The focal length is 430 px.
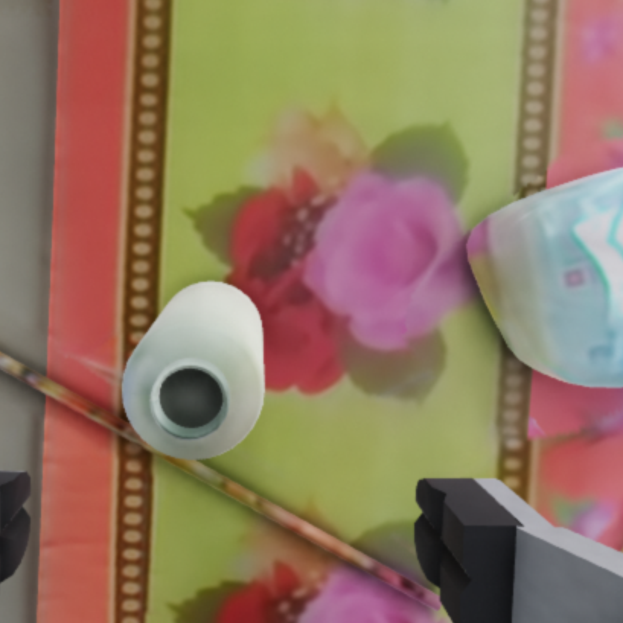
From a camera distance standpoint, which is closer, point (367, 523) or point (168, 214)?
point (168, 214)

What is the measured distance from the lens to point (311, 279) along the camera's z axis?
9.69 inches

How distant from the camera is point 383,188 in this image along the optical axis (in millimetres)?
246

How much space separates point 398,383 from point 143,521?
16.8 centimetres

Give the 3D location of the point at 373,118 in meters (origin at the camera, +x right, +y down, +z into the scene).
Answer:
(0.034, -0.111, 0.239)

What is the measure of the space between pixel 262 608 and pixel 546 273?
244 millimetres

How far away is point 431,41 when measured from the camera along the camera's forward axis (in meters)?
0.238

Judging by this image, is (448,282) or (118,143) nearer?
(118,143)

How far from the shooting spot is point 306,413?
0.257 meters

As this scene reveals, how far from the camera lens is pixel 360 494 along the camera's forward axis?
0.270 meters

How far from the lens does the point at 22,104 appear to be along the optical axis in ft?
0.666

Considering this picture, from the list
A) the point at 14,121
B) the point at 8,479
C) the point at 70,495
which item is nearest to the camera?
the point at 8,479

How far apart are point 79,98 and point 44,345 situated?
140 mm

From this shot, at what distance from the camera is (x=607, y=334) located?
0.235 meters

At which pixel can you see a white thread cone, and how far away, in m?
(204, 337), 0.136 m

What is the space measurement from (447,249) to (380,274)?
0.136ft

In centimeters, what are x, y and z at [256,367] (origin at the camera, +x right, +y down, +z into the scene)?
(-1.9, 1.8, 14.2)

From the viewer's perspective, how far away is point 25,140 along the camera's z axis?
206 mm
